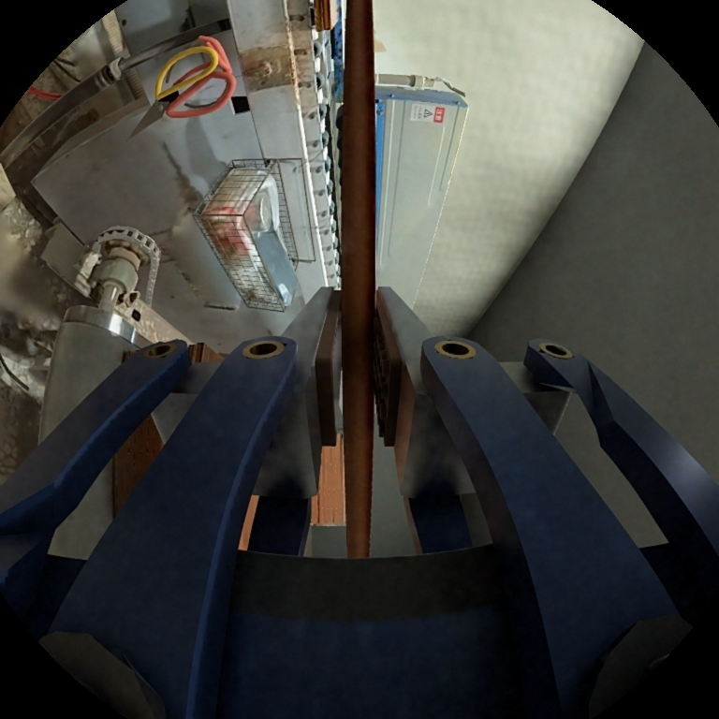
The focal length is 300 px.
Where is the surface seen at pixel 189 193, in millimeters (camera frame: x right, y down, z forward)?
(-373, -365, 501)

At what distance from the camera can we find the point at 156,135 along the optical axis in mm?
346

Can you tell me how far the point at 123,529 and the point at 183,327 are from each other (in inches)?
51.98

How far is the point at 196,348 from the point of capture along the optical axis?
260mm

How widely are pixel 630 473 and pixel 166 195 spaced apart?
761mm

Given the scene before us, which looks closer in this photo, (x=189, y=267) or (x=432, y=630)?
(x=432, y=630)

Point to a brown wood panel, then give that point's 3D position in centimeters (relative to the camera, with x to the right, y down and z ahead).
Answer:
(359, 507), at (0.0, 5.0, 9.1)

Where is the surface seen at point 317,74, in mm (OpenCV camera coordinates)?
(-54, -368, 251)

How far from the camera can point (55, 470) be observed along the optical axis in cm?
1.6

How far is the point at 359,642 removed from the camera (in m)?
0.012

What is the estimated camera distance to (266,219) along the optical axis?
39.9cm

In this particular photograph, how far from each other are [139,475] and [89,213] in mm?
728

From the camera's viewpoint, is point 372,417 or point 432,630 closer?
point 432,630

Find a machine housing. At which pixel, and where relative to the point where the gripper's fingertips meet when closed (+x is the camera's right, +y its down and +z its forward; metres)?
[416,95], offset (0.100, -0.445, 0.262)

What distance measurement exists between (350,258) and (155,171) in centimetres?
66.3

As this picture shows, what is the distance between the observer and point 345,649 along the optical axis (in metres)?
0.012

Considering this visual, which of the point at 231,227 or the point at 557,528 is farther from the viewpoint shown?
the point at 231,227

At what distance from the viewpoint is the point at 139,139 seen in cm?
34.2

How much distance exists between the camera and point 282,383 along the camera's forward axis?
0.107 feet
